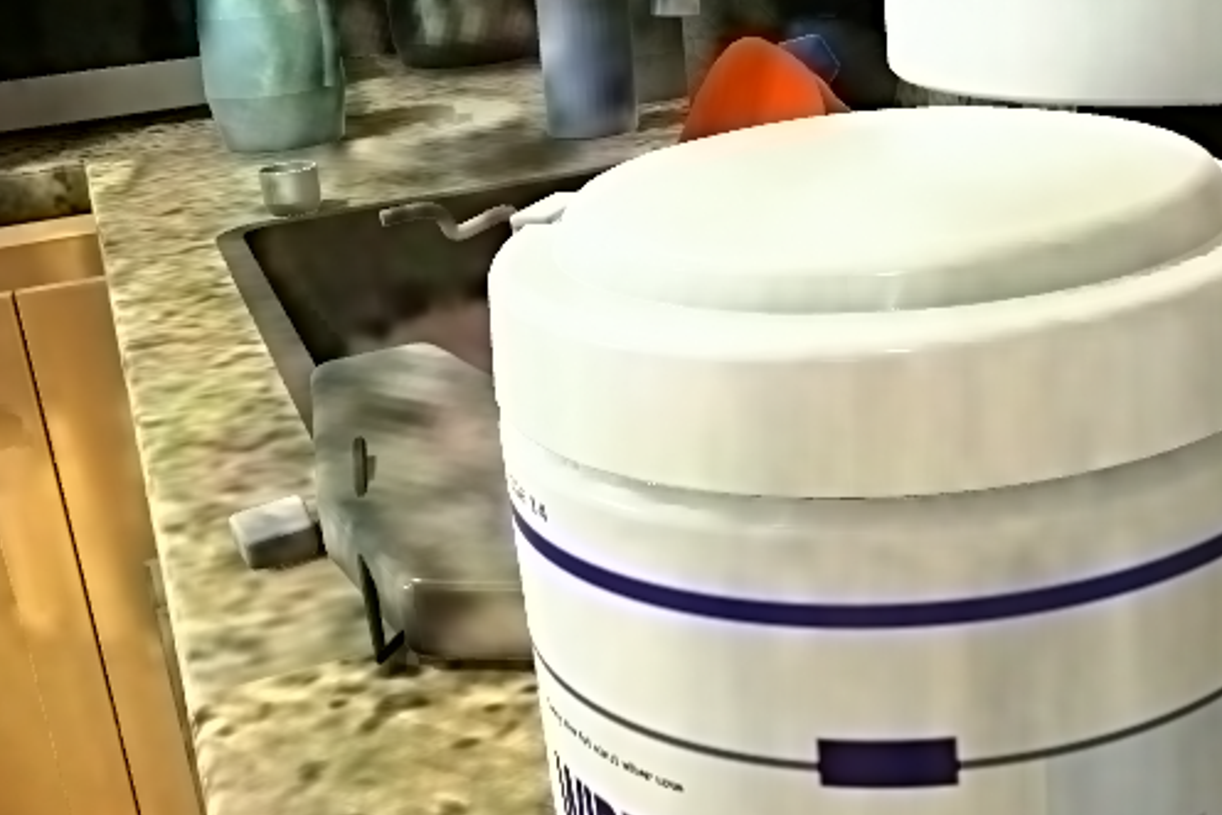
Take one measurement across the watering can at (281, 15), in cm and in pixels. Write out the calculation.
True size ≈ 12.4 cm
Edge pixels: (197, 31), (335, 6)
Size in pixels = √((335 − 197)² + (31 − 6)²) = 140 px
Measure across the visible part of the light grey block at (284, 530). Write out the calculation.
True size ≈ 2.9 cm
Edge pixels: (237, 545), (312, 522)
Size in pixels = √((312 − 237)² + (545 − 522)²) = 78 px
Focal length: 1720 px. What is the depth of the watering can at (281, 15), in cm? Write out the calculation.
Depth = focal length × true size ÷ size in pixels = 1720 × 12.4 ÷ 140 = 152.3 cm
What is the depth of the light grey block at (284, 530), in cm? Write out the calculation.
Depth = focal length × true size ÷ size in pixels = 1720 × 2.9 ÷ 78 = 63.9 cm
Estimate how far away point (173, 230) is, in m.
1.229
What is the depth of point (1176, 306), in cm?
18.4
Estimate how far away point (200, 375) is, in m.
0.892
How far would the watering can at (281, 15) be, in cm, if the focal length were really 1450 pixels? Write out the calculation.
Depth = focal length × true size ÷ size in pixels = 1450 × 12.4 ÷ 140 = 128.4 cm
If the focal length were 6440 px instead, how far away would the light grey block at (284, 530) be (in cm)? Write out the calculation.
Depth = focal length × true size ÷ size in pixels = 6440 × 2.9 ÷ 78 = 239.4 cm
